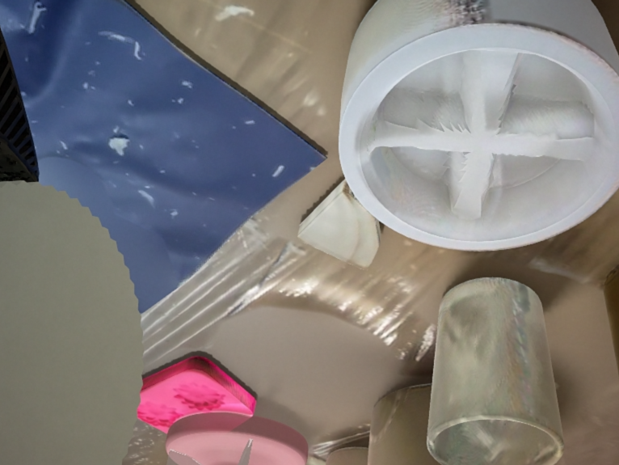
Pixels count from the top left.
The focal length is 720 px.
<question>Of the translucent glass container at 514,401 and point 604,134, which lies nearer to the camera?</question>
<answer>point 604,134</answer>
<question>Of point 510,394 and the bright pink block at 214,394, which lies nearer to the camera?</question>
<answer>point 510,394</answer>
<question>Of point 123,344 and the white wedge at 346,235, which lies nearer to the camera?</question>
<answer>point 123,344</answer>
